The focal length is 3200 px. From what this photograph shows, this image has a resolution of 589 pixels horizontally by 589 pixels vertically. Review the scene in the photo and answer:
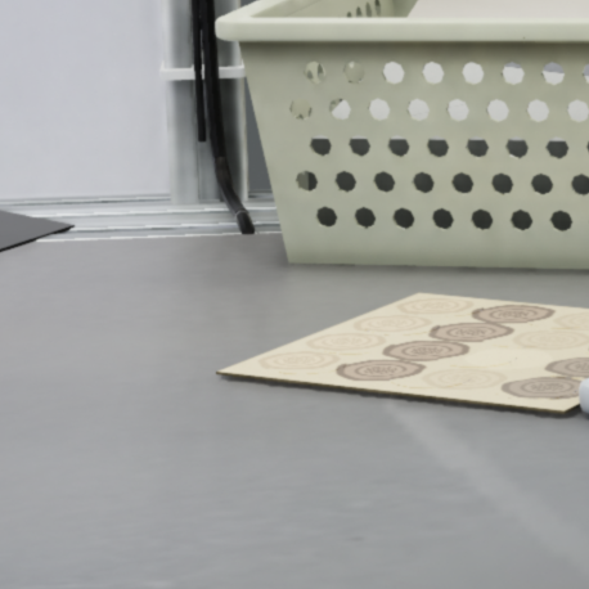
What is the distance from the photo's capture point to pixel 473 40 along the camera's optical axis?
3.501 feet

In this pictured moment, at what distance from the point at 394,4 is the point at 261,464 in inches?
17.81

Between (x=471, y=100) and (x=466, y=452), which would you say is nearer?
(x=466, y=452)

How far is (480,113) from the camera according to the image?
3.557 ft

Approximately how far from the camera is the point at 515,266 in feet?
3.61

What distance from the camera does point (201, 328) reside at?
1.03 metres

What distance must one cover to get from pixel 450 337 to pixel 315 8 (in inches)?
8.95

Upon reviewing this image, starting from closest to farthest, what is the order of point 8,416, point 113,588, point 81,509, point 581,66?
point 113,588 < point 81,509 < point 8,416 < point 581,66

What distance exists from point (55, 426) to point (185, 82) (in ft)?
1.13

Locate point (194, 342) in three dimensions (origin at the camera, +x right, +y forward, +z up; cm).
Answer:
(-3.1, 101.0, -1.5)

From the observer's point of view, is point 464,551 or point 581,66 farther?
point 581,66

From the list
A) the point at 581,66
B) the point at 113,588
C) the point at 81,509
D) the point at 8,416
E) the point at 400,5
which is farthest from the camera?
the point at 400,5

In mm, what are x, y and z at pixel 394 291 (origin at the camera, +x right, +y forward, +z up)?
(33, 1074, 1)

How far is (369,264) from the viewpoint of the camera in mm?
1115

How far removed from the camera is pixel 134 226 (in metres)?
1.20

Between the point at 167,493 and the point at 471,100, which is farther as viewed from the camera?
the point at 471,100

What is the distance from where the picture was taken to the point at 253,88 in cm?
110.4

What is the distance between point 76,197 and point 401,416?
1.259 ft

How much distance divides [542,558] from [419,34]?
338mm

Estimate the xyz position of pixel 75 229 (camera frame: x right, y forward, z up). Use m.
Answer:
(-0.082, 1.204, 0.024)

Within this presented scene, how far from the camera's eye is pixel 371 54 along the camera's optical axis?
1087mm

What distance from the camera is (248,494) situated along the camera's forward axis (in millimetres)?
835

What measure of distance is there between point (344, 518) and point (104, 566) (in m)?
0.07
